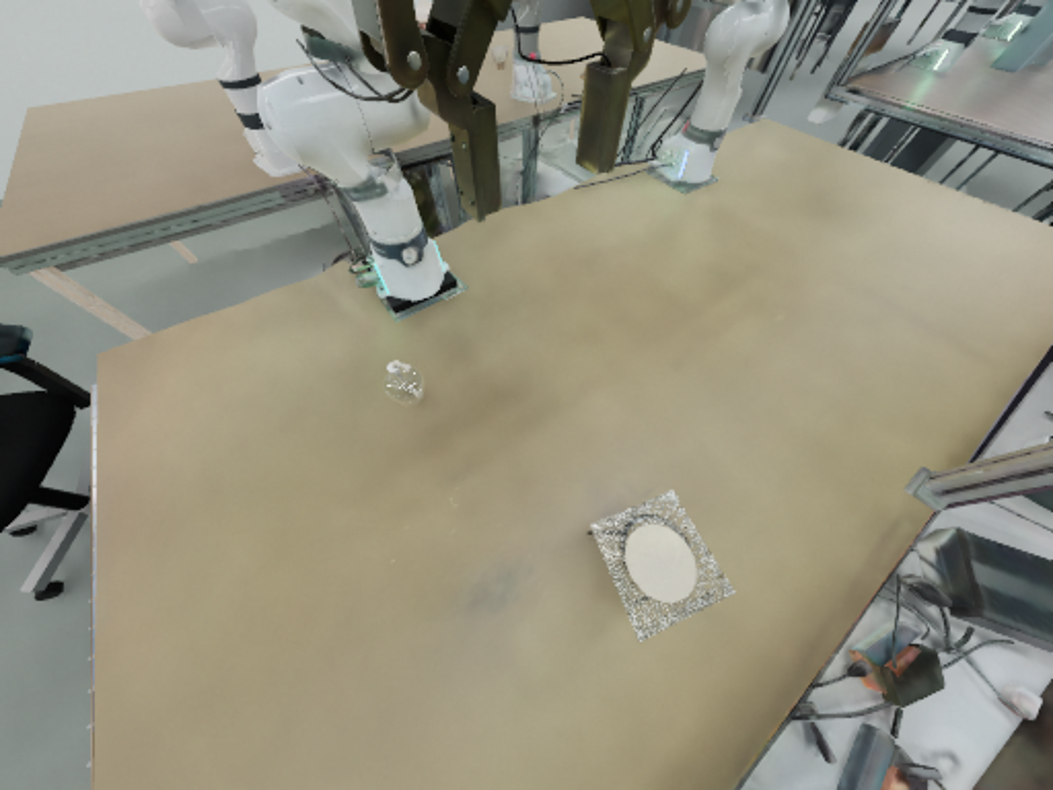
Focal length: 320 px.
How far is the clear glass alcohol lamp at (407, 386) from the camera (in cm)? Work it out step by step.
True size ~ 7.4 cm
Edge pixels: (382, 386), (423, 386)
Size in pixels = 423 - 382 = 41 px
Distance = focal length * true size / size in pixels = 320 * 7.4 / 41 = 57.8 cm
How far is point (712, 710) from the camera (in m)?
0.404
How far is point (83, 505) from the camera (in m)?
1.126
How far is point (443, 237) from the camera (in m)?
0.920
